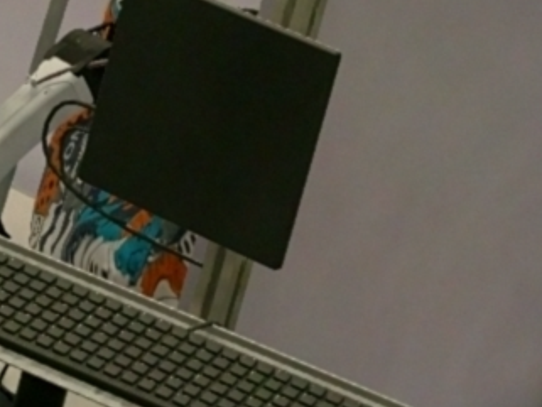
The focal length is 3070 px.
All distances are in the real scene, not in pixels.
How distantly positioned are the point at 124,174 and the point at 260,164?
0.555ft

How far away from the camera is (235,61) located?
10.114ft

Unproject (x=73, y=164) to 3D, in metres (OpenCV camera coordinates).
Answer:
(-0.265, -0.052, 4.107)

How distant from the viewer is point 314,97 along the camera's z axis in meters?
3.036

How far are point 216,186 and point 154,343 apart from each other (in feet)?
0.717

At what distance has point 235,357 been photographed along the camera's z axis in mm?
2951

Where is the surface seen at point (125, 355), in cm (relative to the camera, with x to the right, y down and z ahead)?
(-13.9, 14.5, 293.4)

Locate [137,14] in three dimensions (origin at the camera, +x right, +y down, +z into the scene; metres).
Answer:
(-0.137, -0.194, 3.142)

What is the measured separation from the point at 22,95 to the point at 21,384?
0.394 metres

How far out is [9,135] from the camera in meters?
3.515

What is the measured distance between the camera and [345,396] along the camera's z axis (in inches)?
115.30

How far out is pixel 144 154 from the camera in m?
3.154

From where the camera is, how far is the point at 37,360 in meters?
2.929

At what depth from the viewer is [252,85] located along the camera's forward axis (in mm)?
3074

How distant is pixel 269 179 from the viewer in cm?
307.4

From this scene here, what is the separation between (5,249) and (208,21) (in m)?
0.308

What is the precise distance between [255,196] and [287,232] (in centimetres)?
5.0
